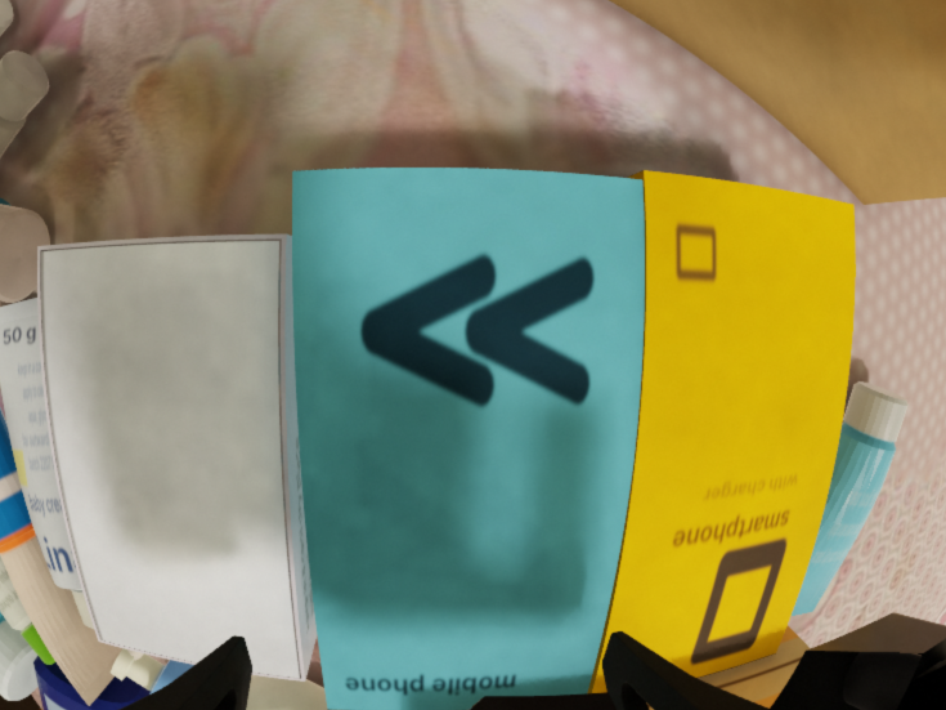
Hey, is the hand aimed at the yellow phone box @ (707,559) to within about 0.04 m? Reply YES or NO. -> NO
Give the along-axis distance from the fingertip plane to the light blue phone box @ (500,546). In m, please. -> 0.021 m
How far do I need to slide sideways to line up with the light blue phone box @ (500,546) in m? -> 0.020 m right
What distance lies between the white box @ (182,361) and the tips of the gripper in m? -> 0.111 m
